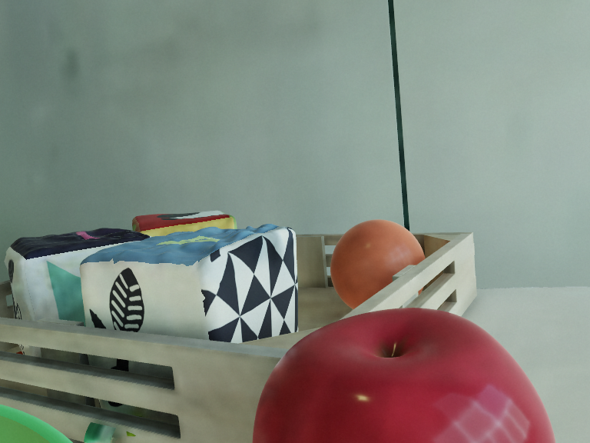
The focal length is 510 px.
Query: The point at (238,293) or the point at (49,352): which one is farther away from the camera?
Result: the point at (49,352)
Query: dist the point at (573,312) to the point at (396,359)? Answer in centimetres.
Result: 30.2 centimeters
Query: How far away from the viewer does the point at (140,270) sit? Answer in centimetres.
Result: 22.9 centimeters
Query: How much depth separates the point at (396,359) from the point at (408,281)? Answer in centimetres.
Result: 15.6 centimeters
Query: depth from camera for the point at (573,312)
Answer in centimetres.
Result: 36.0 centimeters
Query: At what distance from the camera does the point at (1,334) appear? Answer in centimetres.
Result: 26.8 centimeters
